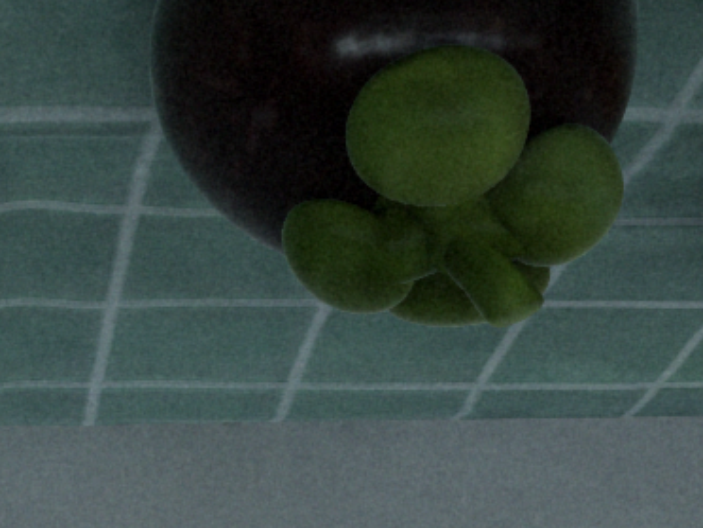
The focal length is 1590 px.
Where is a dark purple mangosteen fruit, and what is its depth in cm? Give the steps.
Position in the image: (369, 72)
Endpoints: (149, 37), (632, 88)
Size in pixels = sqrt((632 - 149)^2 + (88 - 37)^2) = 486 px
Actual size ≈ 6.1 cm
Distance from the camera = focal length * actual size / size in pixels = 1590 * 6.1 / 486 = 20.0 cm
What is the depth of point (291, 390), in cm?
38.2
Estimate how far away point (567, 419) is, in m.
0.41
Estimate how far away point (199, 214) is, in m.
0.30
